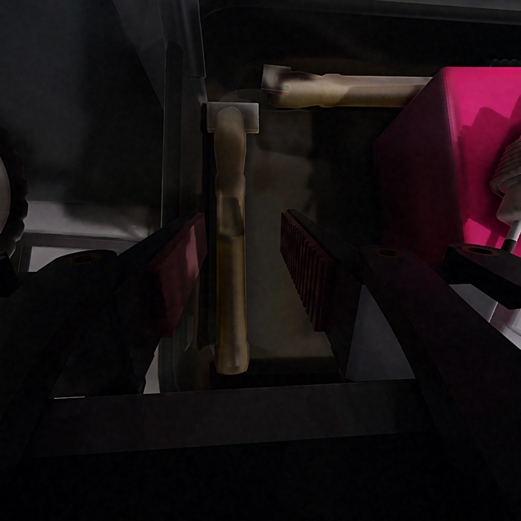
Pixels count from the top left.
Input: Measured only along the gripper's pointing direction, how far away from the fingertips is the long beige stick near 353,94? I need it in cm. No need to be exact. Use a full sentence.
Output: Along where the gripper points, the separation between its tips and the long beige stick near 353,94 is 8 cm.
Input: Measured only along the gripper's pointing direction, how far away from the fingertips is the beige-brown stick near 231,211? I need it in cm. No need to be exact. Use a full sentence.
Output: Along where the gripper points, the separation between its tips and the beige-brown stick near 231,211 is 4 cm.
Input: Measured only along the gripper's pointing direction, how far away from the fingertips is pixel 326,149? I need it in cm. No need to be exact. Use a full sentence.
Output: Along where the gripper points, the separation between its tips and pixel 326,149 is 10 cm.
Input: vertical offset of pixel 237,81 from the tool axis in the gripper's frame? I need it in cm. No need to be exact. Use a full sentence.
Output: In the tool frame, the vertical correction needed to align with pixel 237,81 is 10 cm up.
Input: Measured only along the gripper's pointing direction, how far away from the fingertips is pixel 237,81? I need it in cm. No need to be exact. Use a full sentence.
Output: Along where the gripper points, the separation between its tips and pixel 237,81 is 12 cm.
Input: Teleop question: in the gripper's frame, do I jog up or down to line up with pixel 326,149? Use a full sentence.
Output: To aim directly at pixel 326,149, the end effector must shift, in its own frame, up.
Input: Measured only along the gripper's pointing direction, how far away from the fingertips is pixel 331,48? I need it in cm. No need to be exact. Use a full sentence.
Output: Along where the gripper points, the separation between its tips and pixel 331,48 is 9 cm.
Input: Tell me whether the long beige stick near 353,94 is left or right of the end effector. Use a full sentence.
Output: The long beige stick near 353,94 lies to the gripper's right.
